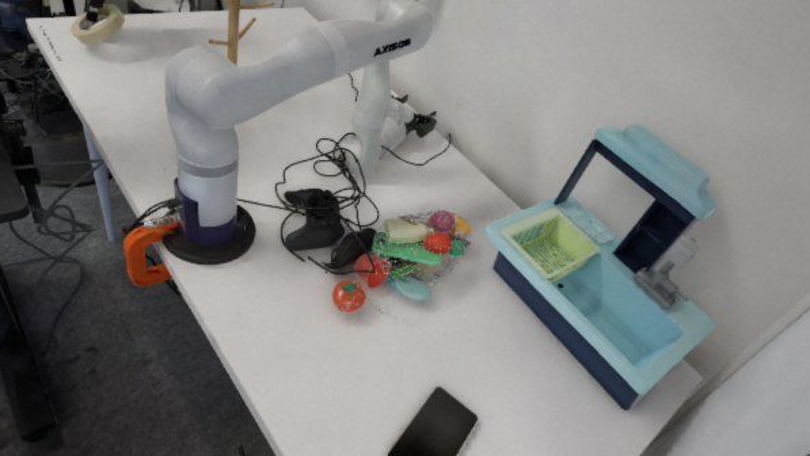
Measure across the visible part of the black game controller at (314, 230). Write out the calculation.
Physical size: about 8.7 cm
Opposite edges: (297, 230), (344, 230)
Size in the image = 344 - 297 = 47 px
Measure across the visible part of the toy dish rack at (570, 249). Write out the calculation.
Physical size: about 15.0 cm
Opposite edges: (528, 218), (578, 268)
Size in the image = sqrt((578 - 528)^2 + (268 - 218)^2) = 71 px
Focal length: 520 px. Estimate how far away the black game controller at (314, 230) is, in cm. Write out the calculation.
Depth = focal length * physical size / size in the image = 520 * 8.7 / 47 = 96.3 cm
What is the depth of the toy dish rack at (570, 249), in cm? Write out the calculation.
Depth = focal length * physical size / size in the image = 520 * 15.0 / 71 = 109.9 cm
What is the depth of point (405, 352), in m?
0.89
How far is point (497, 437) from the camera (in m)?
0.82
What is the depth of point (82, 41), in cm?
118.5
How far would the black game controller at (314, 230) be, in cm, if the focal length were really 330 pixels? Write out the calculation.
Depth = focal length * physical size / size in the image = 330 * 8.7 / 47 = 61.1 cm
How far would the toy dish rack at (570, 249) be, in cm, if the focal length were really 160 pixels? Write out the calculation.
Depth = focal length * physical size / size in the image = 160 * 15.0 / 71 = 33.8 cm
